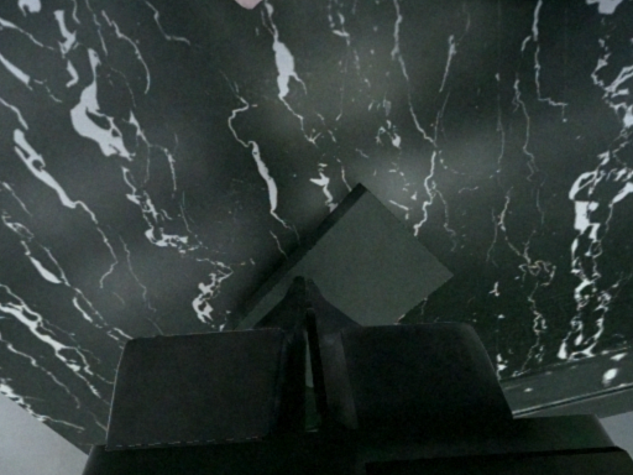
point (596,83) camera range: 18.0cm.
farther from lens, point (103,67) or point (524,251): Point (524,251).
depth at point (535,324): 25.3cm.
